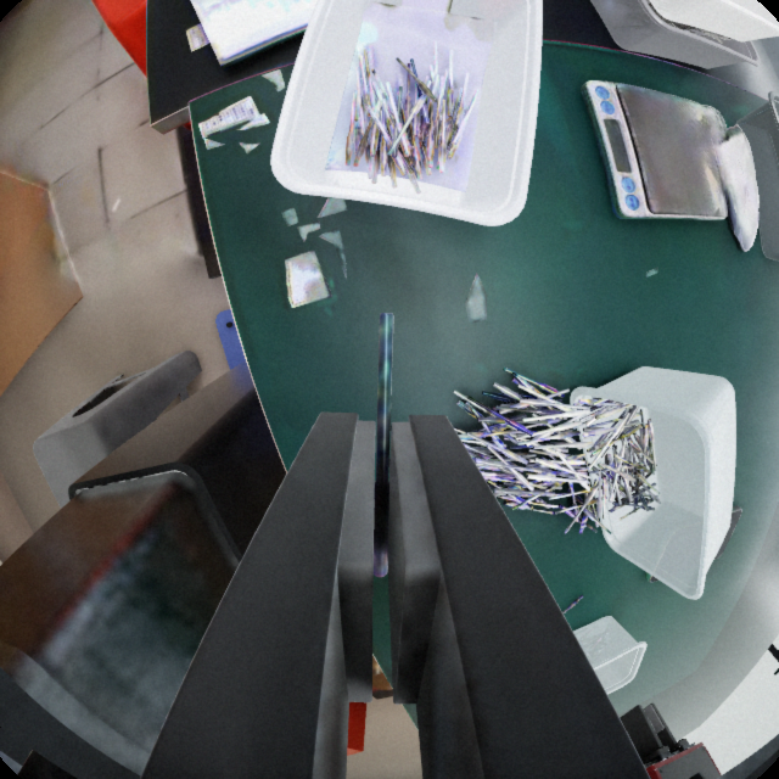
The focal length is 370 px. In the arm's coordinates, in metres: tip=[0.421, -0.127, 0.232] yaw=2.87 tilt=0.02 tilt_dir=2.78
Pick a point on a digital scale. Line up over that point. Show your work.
Digital scale: at (663, 145)
Spot straight below the gripper: (374, 344)
Offset right in the image ≈ 0.203 m
Offset up in the image ≈ 0.165 m
Image right, in the arm's axes = (cos(yaw), sin(yaw)) = (cos(2.87), sin(2.87)) = (-0.963, 0.268)
Image up, in the arm's axes = (-sin(yaw), cos(yaw)) = (-0.268, -0.963)
Move = offset right · image right + offset up · image up = 0.203 · (-0.963, 0.268) + 0.165 · (-0.268, -0.963) = (-0.240, -0.104) m
Target = tip + move = (0.421, -0.127) + (-0.240, -0.104) = (0.181, -0.231) m
Length of the move = √((-0.240)² + (-0.104)²) = 0.262 m
Lined up to begin with (within 0.02 m)? 0.262 ≥ 0.02, so no
